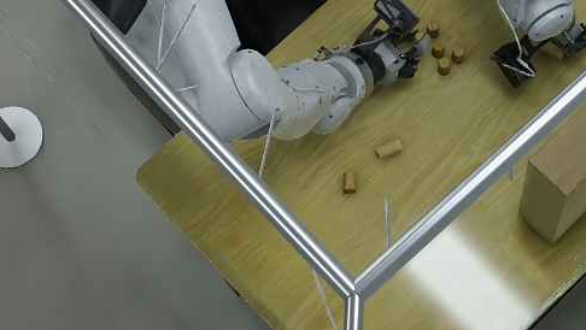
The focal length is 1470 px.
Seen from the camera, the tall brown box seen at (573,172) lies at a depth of 6.7 feet.
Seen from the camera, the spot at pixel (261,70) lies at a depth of 6.2 feet.
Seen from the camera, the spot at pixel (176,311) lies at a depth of 10.0 feet.
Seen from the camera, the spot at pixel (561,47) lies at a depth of 7.8 feet.
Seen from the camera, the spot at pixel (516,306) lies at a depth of 7.4 feet.
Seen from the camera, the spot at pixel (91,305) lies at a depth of 10.1 feet.
